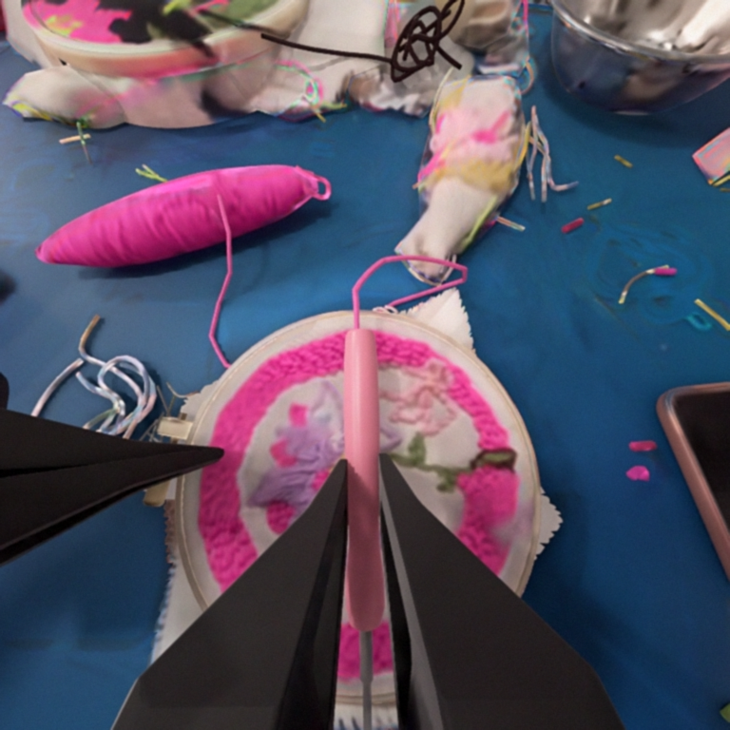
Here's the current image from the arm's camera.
### Compute the norm of the vector from the pink punch needle seen at <365, 507> to the pink yarn strand seen at <454, 265>.
4.5 inches.

### Tell me the distance from the camera to the pink yarn spool seen at <145, 219>.
6.8 inches.

### Which of point <43, 12> and point <210, 504> is at the front, depth-wise?
Point <210, 504>.

### How do the pink yarn strand seen at <454, 265> and the pink punch needle seen at <365, 507> compare, which is closer to the camera?
The pink punch needle.

### Taking 10 inches as the threshold, is point <280, 466> beyond it from the camera? Yes or no?
No.

### If I'm looking through this camera, how far away is point <707, 482>?
5.5 inches.

### Estimate depth: point <718, 413>.
5.9 inches.

